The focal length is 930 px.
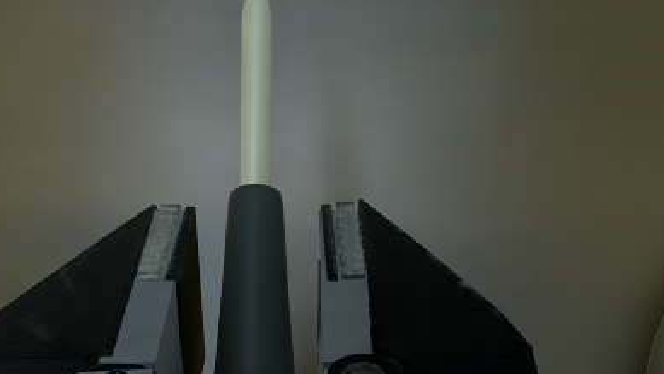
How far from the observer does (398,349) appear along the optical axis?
10.0 cm

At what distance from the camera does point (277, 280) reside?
130mm

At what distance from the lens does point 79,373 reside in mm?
96

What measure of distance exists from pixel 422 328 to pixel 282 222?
37mm

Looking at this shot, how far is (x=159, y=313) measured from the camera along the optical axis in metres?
0.106

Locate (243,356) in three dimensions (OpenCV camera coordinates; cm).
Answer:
(-1.2, 2.3, 12.5)

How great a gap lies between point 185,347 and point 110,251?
0.016 meters

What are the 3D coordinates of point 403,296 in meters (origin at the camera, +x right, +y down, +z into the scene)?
(0.008, 0.013, 0.109)

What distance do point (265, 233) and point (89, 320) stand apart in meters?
0.034

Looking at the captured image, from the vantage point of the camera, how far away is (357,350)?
0.329ft

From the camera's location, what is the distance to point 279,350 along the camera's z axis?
0.415 ft

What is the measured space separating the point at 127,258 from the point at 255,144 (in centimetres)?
2.9

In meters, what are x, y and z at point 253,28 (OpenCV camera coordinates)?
(-0.012, -0.024, 0.144)

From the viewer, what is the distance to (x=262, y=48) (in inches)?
5.64

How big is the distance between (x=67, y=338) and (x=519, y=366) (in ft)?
0.161

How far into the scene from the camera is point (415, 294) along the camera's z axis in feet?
0.361

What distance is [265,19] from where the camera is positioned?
14.5 cm
